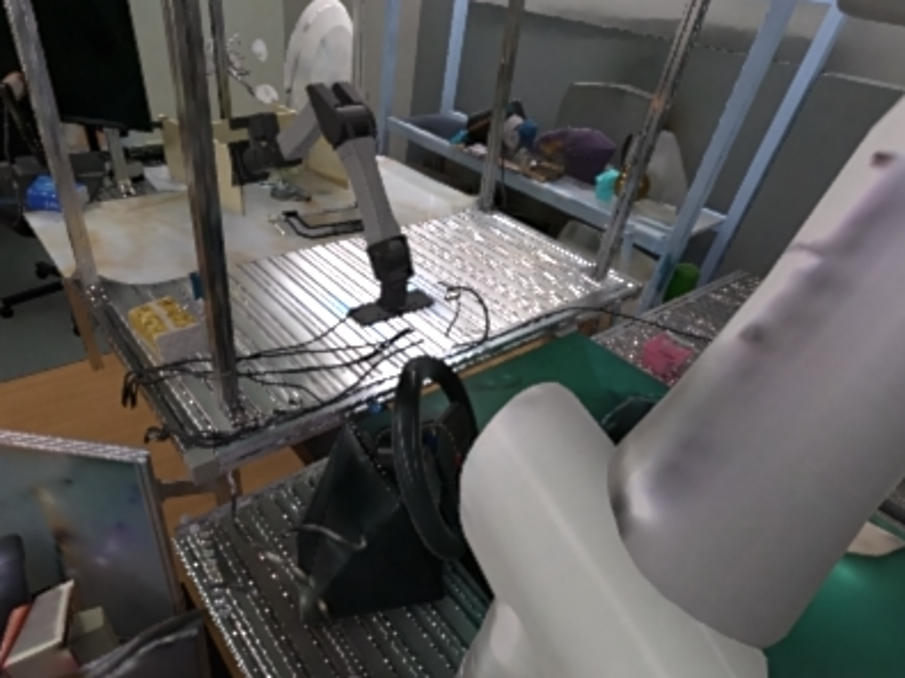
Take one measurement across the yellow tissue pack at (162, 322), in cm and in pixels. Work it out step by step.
True span ≈ 13.6 cm
Edges: (144, 304), (194, 354)
Span in pixels = √((194 − 144)² + (354 − 304)²) = 71 px
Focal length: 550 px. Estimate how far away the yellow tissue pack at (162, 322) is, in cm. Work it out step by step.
Depth = focal length × true span / span in pixels = 550 × 13.6 / 71 = 105.4 cm
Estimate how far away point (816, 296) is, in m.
0.263
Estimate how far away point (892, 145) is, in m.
0.251
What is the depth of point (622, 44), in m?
2.347
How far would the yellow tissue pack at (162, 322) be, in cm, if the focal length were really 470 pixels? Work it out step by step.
Depth = focal length × true span / span in pixels = 470 × 13.6 / 71 = 90.0 cm
